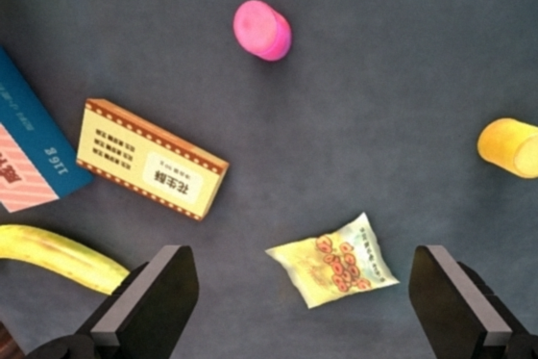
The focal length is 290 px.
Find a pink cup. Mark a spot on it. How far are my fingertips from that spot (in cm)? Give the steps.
Where the fingertips would meet: at (303, 266), depth ≈ 9.9 cm
Pink cup: at (262, 38), depth ≈ 18.5 cm
Forward = object depth - fingertip depth = 18.5 - 9.9 = 8.6 cm
Right of the fingertips ≈ -2.7 cm
Down from the fingertips ≈ -12.9 cm
Straight-line distance = √(forward² + right² + down²) = √(8.6² + (-2.7)² + (-12.9)²) = 15.7 cm
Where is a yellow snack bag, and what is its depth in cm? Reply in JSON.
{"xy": [349, 246], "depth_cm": 29.1}
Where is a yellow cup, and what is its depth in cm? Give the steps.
Pixel: (504, 139)
Edge pixels: (512, 172), (527, 124)
Size in pixels = √((527 - 512)² + (172 - 124)²) = 50 px
Actual size ≈ 3.9 cm
Depth = focal length × actual size / size in pixels = 290 × 3.9 / 50 = 22.6 cm
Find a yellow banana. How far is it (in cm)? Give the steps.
Pixel: (55, 245)
Edge pixels: (57, 272), (68, 238)
Size in pixels = √((68 - 57)² + (272 - 238)²) = 36 px
Actual size ≈ 3.6 cm
Depth = focal length × actual size / size in pixels = 290 × 3.6 / 36 = 29.0 cm
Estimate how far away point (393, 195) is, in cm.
28.3
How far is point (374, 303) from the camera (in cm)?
34.4
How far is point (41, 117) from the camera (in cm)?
26.2
